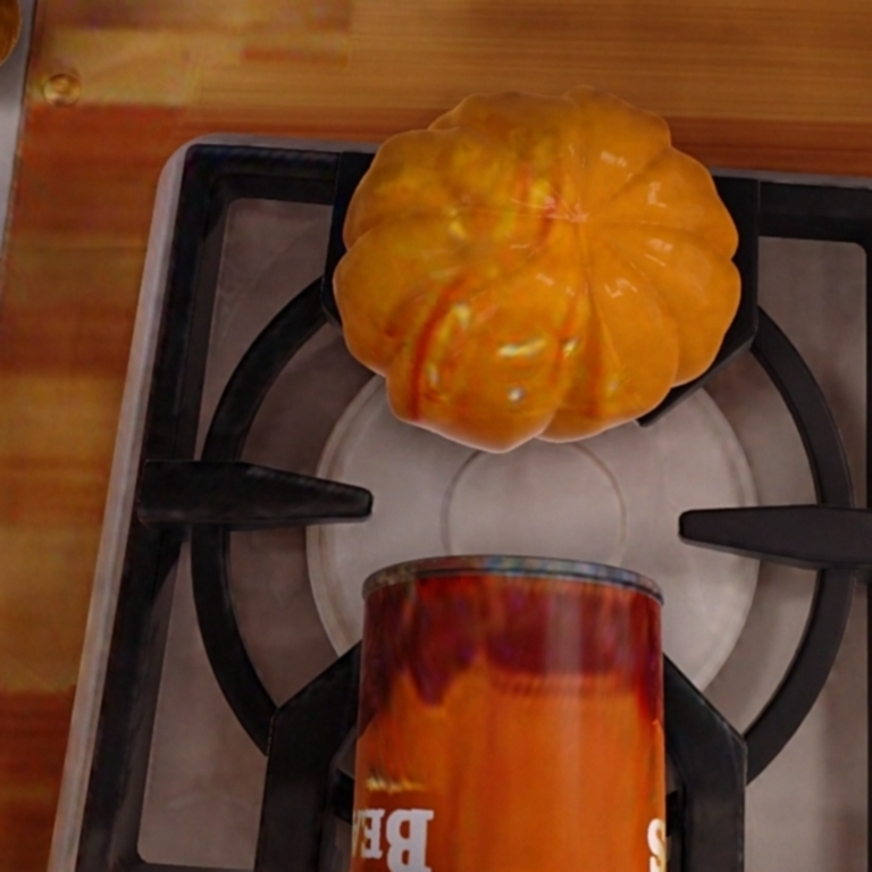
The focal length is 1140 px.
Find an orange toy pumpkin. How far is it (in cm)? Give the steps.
Position in the image: (555, 323)
Edges: (352, 355), (711, 179)
Span in the image = sqrt((711 - 352)^2 + (355 - 179)^2) = 400 px
Physical span: about 6.1 cm
Distance from the camera = focal length * physical span / span in the image = 1140 * 6.1 / 400 = 17.4 cm
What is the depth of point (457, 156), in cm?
16.2
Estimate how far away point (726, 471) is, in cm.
20.7
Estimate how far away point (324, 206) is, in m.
0.22
